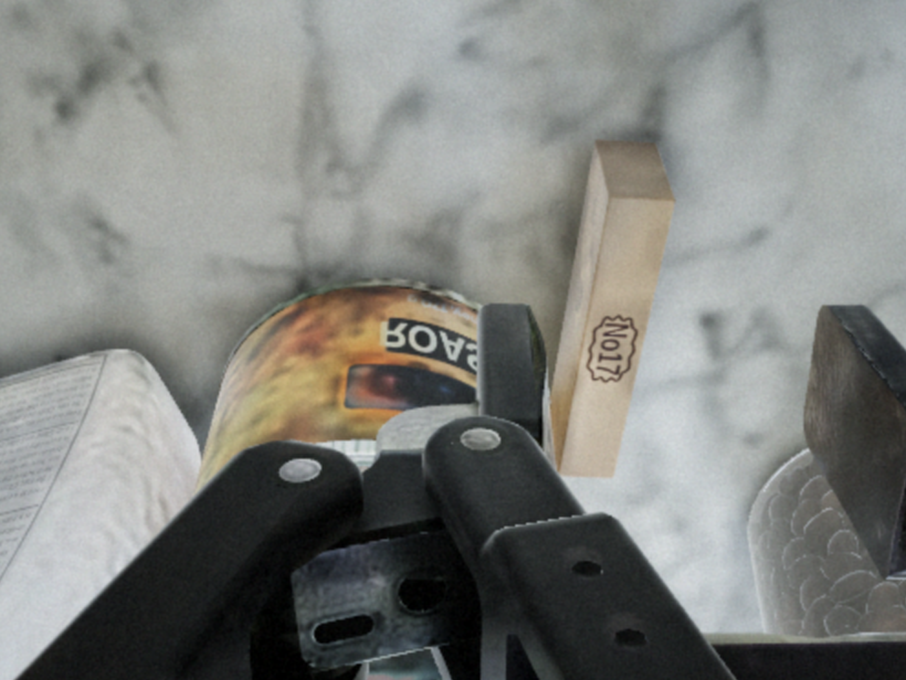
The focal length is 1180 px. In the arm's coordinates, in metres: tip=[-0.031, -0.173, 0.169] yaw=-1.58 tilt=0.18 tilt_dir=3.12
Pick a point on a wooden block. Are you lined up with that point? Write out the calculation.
Wooden block: at (623, 247)
Going straight down, the gripper lands at: (600, 88)
Offset right in the image: about 0.003 m
Offset up in the image: about -0.024 m
Image right, in the arm's axes = (cos(yaw), sin(yaw)) = (cos(-1.58), sin(-1.58)) = (-0.009, -1.000)
Image up, in the arm's axes = (-sin(yaw), cos(yaw)) = (1.000, -0.009)
Move = offset right * image right + offset up * image up = 0.003 * (-0.009, -1.000) + (-0.024) * (1.000, -0.009) = (-0.024, -0.003) m
Goal = tip + move = (-0.031, -0.173) + (-0.024, -0.003) = (-0.055, -0.176) m
Length of the move = sqrt((-0.024)^2 + (-0.003)^2) = 0.024 m
Lined up (within 0.02 m)? 0.024 >= 0.02, so no
